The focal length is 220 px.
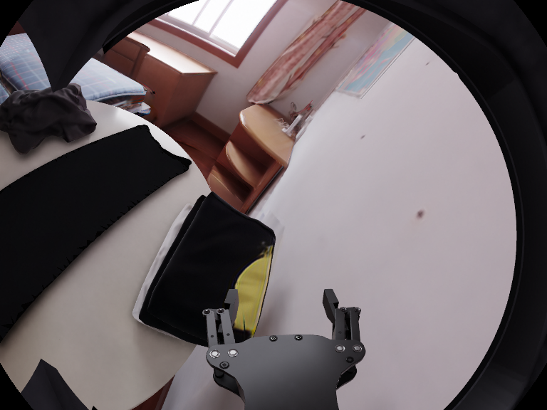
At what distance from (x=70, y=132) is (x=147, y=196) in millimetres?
280

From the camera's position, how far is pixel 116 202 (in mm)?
346

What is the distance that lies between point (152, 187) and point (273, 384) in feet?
1.491

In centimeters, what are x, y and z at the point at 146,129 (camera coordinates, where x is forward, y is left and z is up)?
(53.7, 37.3, 22.3)

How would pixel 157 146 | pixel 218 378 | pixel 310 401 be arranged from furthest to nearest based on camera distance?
pixel 157 146, pixel 218 378, pixel 310 401

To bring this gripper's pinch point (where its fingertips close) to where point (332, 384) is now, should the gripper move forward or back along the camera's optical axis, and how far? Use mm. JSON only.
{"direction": "back", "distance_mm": 92}

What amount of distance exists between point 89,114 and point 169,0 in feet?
2.106

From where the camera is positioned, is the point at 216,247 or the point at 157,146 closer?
the point at 216,247

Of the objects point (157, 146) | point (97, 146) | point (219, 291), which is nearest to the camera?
point (219, 291)

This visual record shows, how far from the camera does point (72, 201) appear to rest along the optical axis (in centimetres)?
27.9

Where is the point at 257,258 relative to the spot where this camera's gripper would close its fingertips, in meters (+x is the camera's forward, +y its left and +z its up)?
(0.180, 0.033, -0.010)

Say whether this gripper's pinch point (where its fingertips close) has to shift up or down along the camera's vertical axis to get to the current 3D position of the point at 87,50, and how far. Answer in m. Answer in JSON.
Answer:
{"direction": "up", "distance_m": 0.089}

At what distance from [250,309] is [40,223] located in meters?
0.382

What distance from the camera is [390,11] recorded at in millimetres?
9

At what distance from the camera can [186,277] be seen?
26.3cm

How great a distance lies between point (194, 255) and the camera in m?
0.292

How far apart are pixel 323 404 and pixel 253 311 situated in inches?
8.92

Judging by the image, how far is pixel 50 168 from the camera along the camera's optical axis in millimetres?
274

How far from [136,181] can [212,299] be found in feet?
1.041

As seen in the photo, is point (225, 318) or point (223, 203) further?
point (223, 203)

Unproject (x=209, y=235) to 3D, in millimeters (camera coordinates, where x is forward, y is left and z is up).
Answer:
(329, 101, -49)

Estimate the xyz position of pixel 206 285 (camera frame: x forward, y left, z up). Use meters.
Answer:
(0.269, 0.089, -0.109)

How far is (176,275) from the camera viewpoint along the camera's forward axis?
0.848ft

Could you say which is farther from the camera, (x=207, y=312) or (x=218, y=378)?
(x=207, y=312)

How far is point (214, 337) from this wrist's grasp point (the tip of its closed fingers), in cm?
7.0

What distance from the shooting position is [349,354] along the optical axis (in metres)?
0.096

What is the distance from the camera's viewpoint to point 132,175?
411 millimetres
